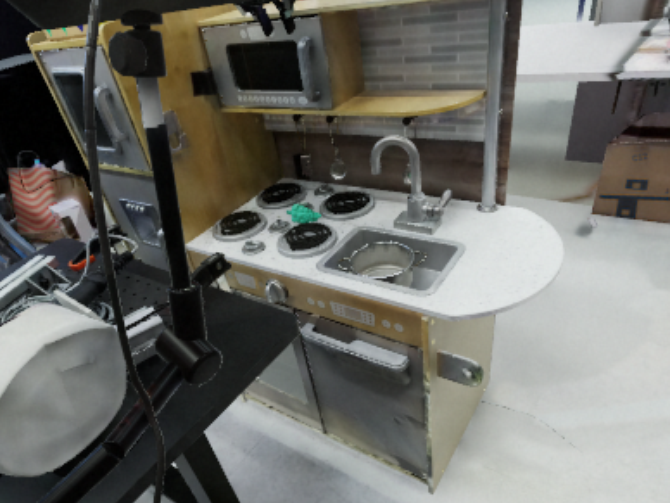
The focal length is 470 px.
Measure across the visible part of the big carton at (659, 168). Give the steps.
Physical span ≈ 45.9 cm
Endpoints: (653, 221), (667, 112)
Apparent span = √((667 − 653)² + (221 − 112)²) = 110 px
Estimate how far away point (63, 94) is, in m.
1.012
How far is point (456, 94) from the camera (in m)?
0.879
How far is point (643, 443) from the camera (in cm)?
113.0
